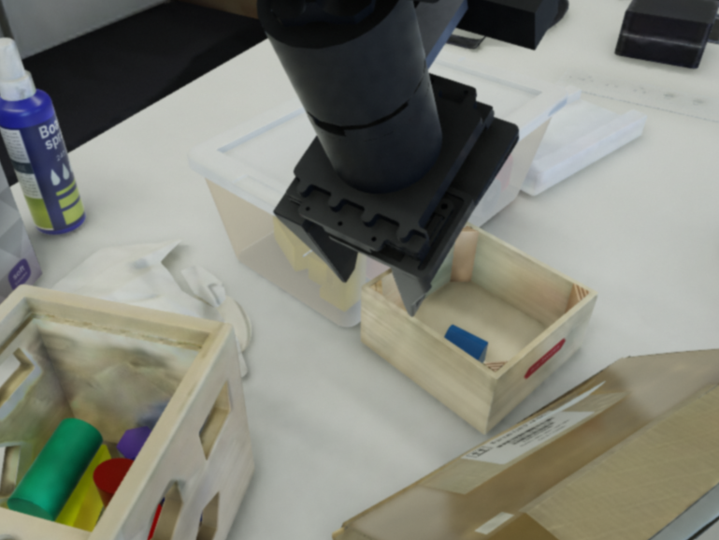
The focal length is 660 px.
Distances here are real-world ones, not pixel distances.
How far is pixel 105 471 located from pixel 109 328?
84 mm

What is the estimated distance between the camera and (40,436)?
1.402ft

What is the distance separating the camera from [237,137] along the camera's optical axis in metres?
0.586

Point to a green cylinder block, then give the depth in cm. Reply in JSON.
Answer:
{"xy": [46, 480], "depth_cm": 38.1}

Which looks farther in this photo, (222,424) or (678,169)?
(678,169)

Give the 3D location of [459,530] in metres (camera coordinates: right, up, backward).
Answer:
(0.047, -0.123, -0.316)

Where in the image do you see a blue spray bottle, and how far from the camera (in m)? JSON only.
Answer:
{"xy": [54, 187], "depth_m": 0.636}

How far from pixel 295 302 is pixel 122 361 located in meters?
0.212

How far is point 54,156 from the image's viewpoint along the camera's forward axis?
62.1 centimetres

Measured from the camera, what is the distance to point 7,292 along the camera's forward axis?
0.575 meters

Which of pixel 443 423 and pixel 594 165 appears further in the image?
pixel 594 165

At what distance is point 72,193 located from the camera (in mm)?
656

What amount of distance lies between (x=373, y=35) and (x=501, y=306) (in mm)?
397

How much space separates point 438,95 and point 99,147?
23.34 inches

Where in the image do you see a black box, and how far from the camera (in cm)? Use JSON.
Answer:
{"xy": [662, 38], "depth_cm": 99.3}

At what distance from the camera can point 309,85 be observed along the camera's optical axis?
0.834 ft

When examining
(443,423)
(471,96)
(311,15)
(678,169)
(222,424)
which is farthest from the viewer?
(678,169)

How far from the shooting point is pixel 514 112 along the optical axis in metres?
0.624

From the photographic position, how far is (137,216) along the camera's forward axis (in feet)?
2.283

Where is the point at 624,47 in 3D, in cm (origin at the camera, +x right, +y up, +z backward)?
(40.5, 34.1, -102.4)
